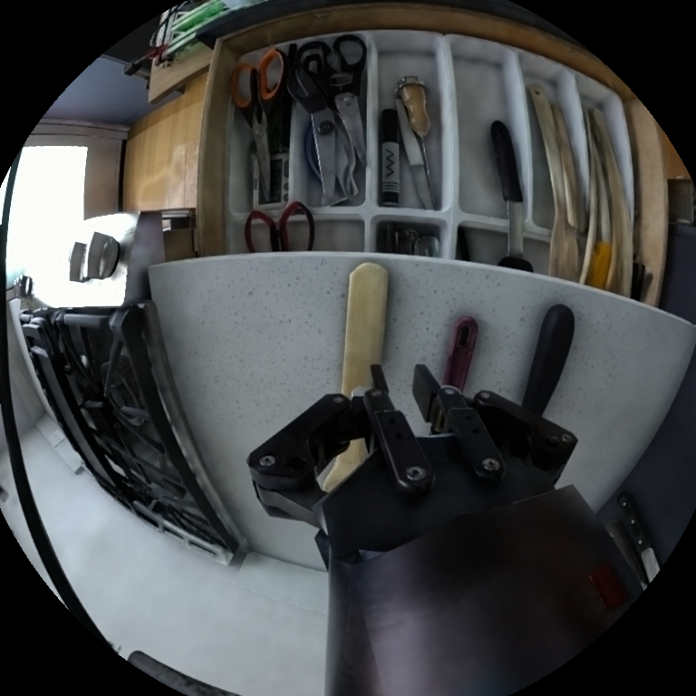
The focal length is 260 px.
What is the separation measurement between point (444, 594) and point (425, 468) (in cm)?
4.7

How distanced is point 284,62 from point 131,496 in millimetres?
852

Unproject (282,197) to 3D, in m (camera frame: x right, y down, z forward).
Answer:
(-0.086, -0.197, 0.299)

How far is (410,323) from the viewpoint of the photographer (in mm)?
193

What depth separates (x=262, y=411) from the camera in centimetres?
25.8

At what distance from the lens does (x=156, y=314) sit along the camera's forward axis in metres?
0.236

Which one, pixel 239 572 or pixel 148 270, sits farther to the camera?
pixel 239 572

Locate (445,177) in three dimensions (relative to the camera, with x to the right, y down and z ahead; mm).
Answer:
(115, -202, 252)

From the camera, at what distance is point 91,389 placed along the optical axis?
15.11 inches

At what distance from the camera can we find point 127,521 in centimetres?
45.7

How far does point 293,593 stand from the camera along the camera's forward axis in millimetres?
384

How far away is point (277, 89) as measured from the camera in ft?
0.658

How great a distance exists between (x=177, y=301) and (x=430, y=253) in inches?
11.37

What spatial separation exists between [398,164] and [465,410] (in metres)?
0.296

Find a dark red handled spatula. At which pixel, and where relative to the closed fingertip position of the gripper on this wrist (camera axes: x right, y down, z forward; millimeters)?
(459,364), offset (54, -7, 20)

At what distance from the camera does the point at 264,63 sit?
0.178 meters

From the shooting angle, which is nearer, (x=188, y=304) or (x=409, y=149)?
(x=188, y=304)

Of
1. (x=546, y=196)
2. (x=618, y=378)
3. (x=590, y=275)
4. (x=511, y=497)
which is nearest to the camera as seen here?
(x=511, y=497)

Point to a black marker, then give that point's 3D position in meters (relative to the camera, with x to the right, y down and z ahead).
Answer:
(392,194), at (0.053, -0.182, 0.274)
